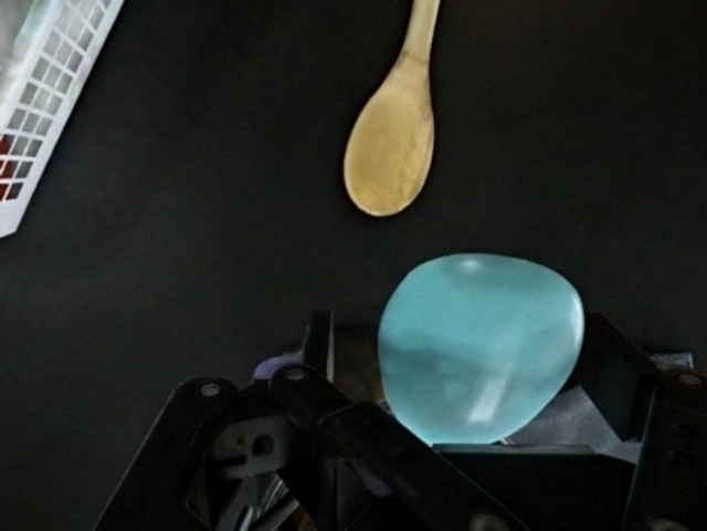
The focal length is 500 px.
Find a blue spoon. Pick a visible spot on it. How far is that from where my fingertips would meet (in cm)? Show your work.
Where the fingertips would meet: pixel (447, 325), depth ~ 16.9 cm
Blue spoon: pixel (486, 336), depth ~ 12.7 cm
Forward = object depth - fingertip depth = 12.7 - 16.9 = -4.2 cm
Right of the fingertips ~ 0.2 cm
Down from the fingertips ~ -0.2 cm
Total distance = sqrt(forward**2 + right**2 + down**2) = sqrt((-4.2)**2 + 0.2**2 + (-0.2)**2) = 4.2 cm
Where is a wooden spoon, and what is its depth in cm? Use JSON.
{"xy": [371, 170], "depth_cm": 35.7}
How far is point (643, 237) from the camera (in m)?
0.422
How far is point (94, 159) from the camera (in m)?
0.325
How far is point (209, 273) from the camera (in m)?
0.350
